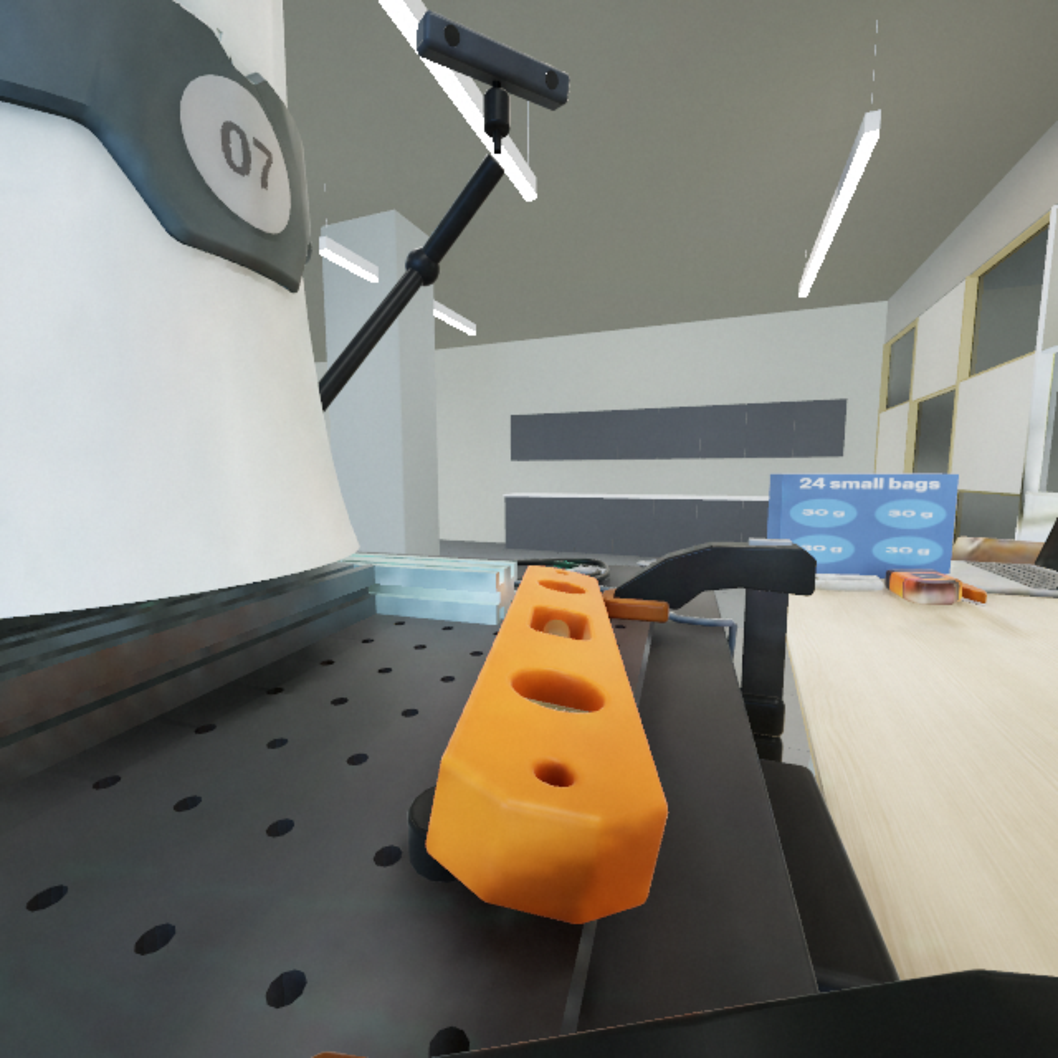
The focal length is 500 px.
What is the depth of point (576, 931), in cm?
7.9
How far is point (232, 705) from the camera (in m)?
0.155
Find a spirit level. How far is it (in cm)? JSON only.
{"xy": [543, 795], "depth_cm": 7.2}
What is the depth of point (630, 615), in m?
0.238
